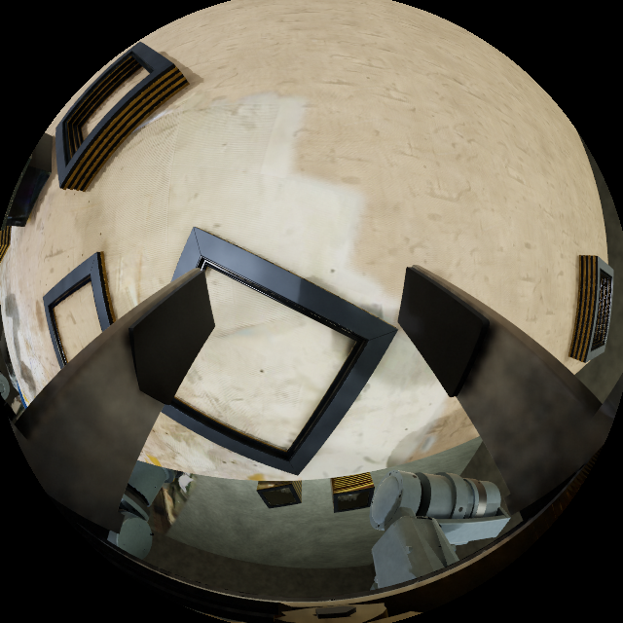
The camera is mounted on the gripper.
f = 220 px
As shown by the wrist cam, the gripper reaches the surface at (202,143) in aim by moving up.
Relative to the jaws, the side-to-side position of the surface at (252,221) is 5cm to the left.
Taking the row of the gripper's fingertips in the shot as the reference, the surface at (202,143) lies above it.
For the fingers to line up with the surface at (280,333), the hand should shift 2cm to the left.
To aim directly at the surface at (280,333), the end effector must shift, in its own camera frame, down.
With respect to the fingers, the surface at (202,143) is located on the left.
